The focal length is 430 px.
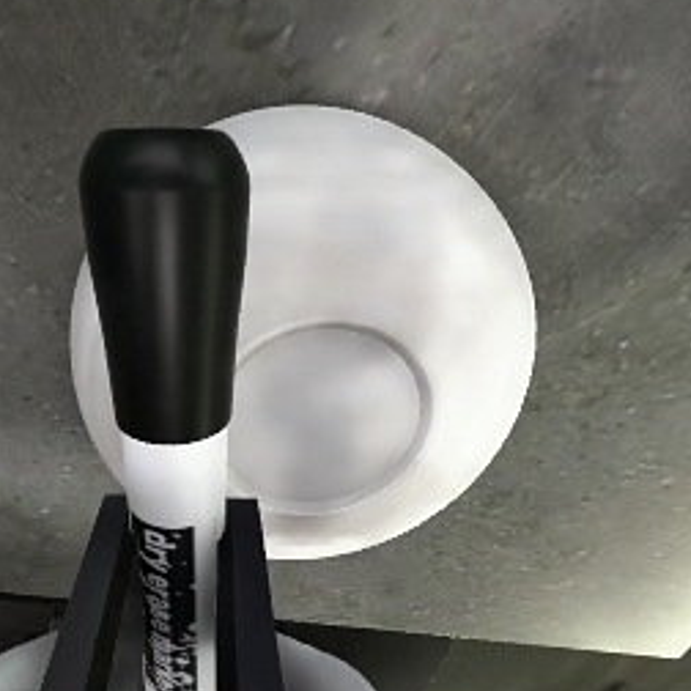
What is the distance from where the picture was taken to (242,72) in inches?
5.72

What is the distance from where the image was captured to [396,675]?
1.633 ft

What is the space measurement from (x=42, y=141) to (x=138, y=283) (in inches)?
5.45

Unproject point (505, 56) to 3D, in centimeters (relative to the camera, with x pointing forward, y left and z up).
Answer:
(17.4, -4.3, 9.3)

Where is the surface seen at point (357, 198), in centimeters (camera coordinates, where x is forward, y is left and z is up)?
(11.4, 0.2, 3.4)

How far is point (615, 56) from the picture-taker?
18.7cm

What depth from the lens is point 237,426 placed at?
0.119 meters

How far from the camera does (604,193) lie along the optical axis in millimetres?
205

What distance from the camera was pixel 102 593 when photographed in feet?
0.155

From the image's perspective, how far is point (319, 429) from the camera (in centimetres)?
12.8

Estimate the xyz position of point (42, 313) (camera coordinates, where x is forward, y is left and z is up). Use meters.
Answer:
(0.146, 0.124, 0.013)

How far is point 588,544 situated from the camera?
0.287 metres

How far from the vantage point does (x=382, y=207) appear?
4.56 inches

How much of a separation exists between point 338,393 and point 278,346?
2.3 cm

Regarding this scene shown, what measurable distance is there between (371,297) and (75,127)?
116mm
